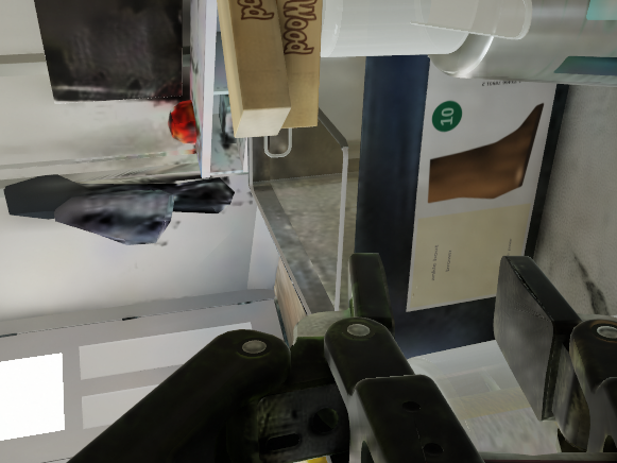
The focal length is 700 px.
Is the wooden block near <267, 116> less than 8.7 centimetres from the camera? (yes/no)
Answer:
no
In terms of distance to the camera, which is greater: point <510, 112> or point <521, 387>?
Answer:
point <510, 112>
How much distance lies between the wooden block near <267, 116> and point <463, 133>, point to point? Give it in centimeters.
Answer:
18.7 centimetres
Of point <386, 362> and point <542, 224>, which is a longer way from the camera?
Answer:
point <542, 224>
